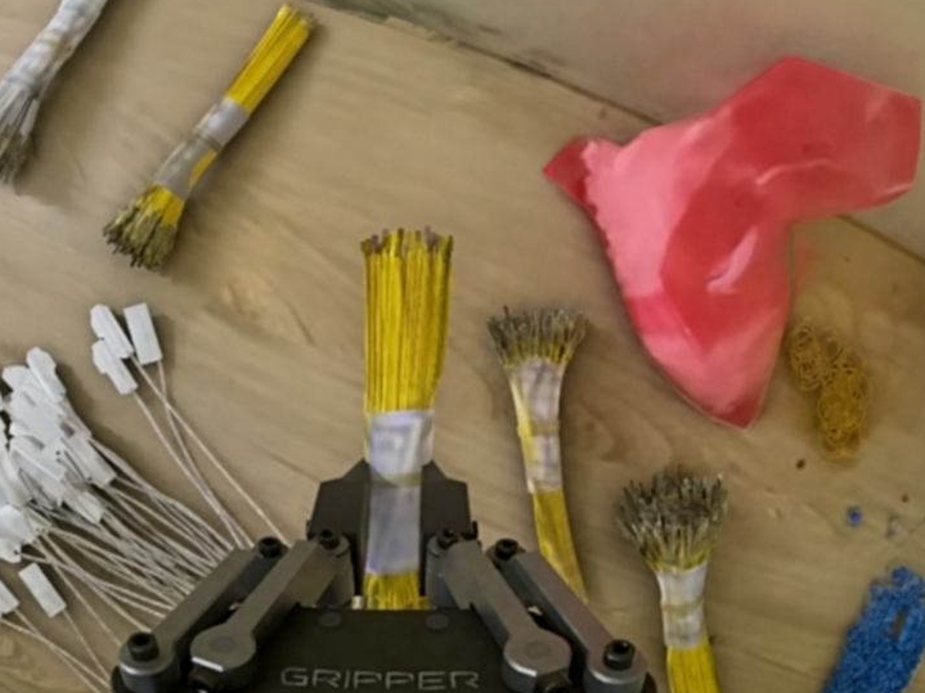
To point right at the red plastic bag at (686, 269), the image-frame shift for the gripper is up.
The approach depth from the fingertips to the red plastic bag is about 3.1 centimetres.
The left-right offset of the red plastic bag with respect to the end effector is 10.6 centimetres right.
